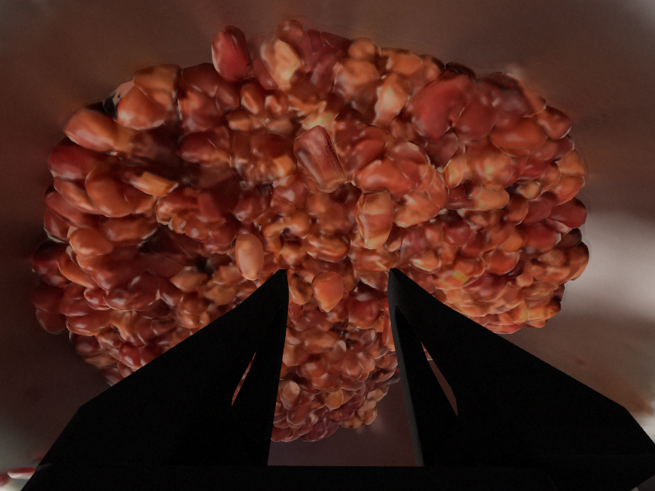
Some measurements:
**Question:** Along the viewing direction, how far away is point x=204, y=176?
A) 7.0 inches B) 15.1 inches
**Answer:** A) 7.0 inches

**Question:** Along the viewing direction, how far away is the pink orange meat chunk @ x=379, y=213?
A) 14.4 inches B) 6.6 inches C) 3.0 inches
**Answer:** B) 6.6 inches

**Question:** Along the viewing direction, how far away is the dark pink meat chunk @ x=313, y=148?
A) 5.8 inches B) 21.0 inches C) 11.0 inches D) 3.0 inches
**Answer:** A) 5.8 inches

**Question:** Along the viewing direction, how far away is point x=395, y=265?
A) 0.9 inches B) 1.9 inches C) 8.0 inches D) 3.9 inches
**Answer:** C) 8.0 inches

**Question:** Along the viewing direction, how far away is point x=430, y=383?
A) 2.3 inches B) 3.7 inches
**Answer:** B) 3.7 inches

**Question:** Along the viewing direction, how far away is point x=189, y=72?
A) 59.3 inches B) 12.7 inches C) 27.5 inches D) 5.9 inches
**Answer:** D) 5.9 inches

